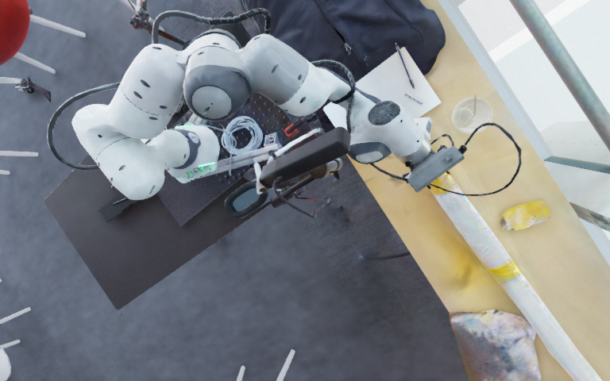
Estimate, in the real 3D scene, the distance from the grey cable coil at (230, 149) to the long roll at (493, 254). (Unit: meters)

The estimated distance from the long roll at (493, 254) to the grey cable coil at (230, 149) is 0.878m.

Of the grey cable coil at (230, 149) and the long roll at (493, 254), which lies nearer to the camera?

In the comparison between the grey cable coil at (230, 149) and the long roll at (493, 254), the closer to the camera is the long roll.

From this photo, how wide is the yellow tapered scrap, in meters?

The real-world width of the yellow tapered scrap is close to 0.070m.

